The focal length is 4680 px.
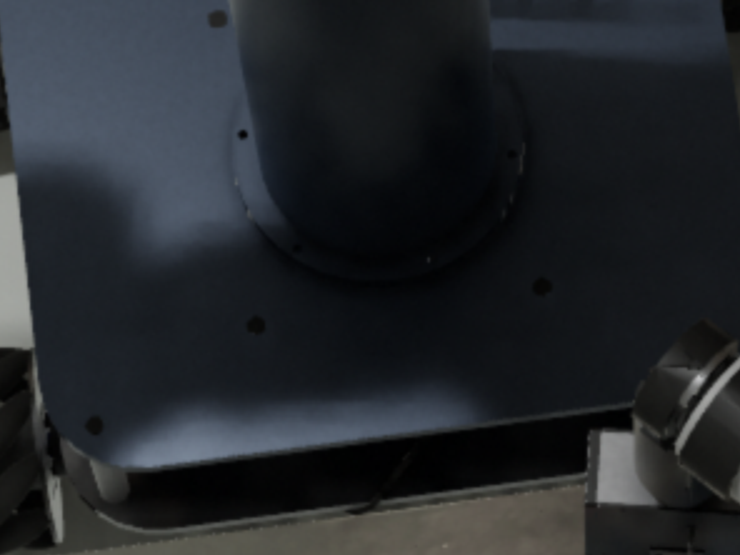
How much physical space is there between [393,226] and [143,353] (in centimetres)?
18.7

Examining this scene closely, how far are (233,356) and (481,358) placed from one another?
0.527 ft

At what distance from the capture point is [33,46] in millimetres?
3118

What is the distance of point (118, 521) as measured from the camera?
3139 mm

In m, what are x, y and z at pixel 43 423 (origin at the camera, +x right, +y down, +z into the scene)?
(-0.223, 0.100, 3.201)

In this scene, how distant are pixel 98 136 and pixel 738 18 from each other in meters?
0.497

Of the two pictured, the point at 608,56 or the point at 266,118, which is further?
the point at 608,56

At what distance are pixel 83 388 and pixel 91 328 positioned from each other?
4.1 cm

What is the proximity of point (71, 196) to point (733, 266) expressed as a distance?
1.434 ft

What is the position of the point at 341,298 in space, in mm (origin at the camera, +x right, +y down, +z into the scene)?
(-19, 14, 3045)

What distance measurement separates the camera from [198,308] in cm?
304.7

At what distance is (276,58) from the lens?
277.5 centimetres

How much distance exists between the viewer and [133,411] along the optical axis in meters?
3.024

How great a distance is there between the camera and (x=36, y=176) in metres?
3.085

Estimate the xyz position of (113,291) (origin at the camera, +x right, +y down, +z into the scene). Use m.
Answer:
(-0.167, 0.009, 3.054)

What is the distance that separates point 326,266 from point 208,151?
118mm

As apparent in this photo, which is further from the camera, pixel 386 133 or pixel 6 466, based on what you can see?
pixel 6 466

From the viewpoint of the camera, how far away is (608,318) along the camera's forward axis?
3031 millimetres

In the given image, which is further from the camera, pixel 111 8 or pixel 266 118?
pixel 111 8

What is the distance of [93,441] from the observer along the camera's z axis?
3018 mm

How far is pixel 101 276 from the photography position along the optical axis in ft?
10.033
